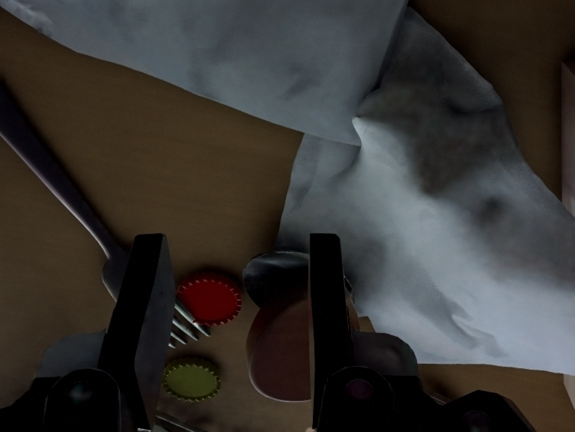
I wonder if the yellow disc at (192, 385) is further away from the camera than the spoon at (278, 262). yes
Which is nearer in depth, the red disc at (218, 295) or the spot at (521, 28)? the spot at (521, 28)
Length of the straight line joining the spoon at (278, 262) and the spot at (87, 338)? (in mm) approx. 177mm
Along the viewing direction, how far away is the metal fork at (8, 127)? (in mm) approx. 259mm
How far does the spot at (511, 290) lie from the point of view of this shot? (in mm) approx. 244mm
